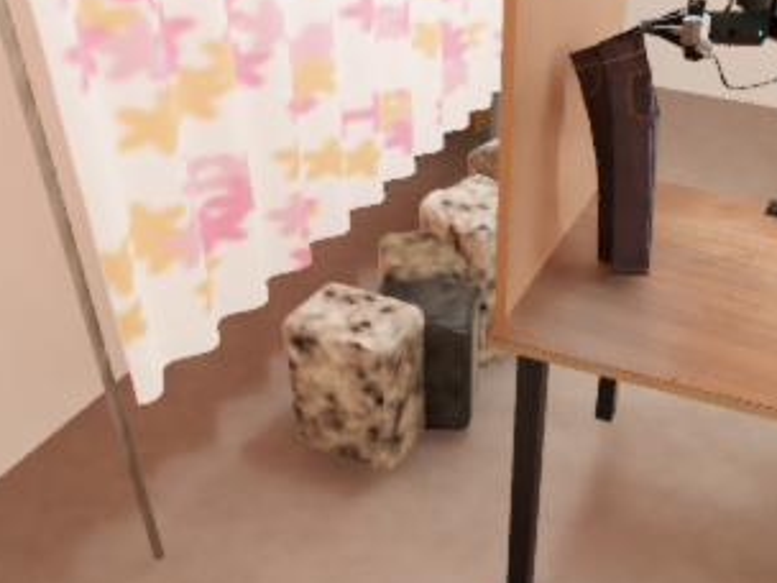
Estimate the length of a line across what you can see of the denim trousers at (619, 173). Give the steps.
Actual size: about 46.9 cm
Edge pixels: (611, 36), (626, 275)
Apparent size = sqrt((626 - 611)^2 + (275 - 36)^2) = 239 px
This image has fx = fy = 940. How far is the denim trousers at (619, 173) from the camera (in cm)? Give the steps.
Distance from the camera = focal length * actual size / apparent size = 940 * 46.9 / 239 = 184.5 cm
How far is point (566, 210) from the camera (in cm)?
203.0
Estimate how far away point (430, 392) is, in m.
2.54
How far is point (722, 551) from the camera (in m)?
2.34
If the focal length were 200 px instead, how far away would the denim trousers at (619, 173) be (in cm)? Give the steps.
Distance from the camera = focal length * actual size / apparent size = 200 * 46.9 / 239 = 39.2 cm
